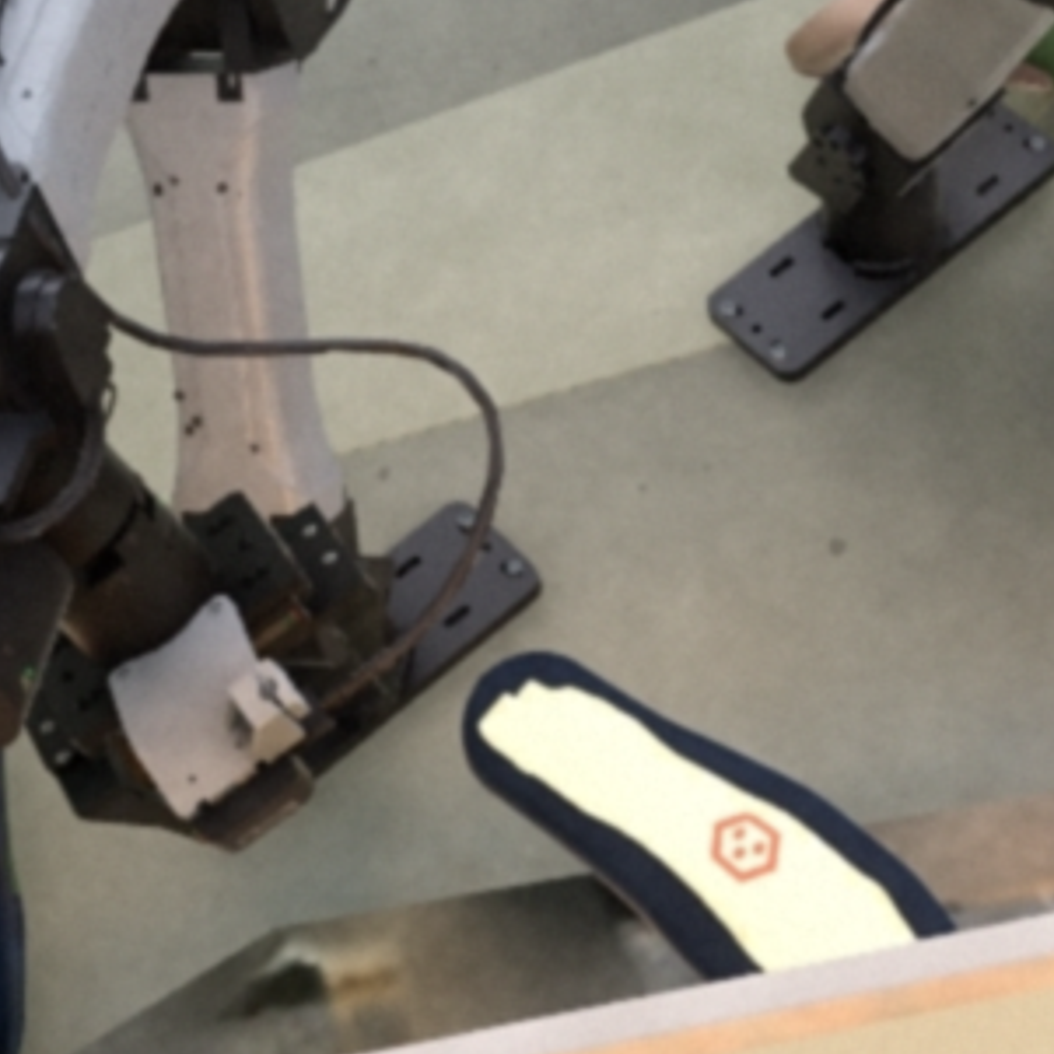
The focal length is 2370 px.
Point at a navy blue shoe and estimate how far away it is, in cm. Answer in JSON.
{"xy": [765, 845], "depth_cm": 94.4}
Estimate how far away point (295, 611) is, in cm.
87.6
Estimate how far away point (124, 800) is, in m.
0.886
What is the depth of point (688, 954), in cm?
93.2
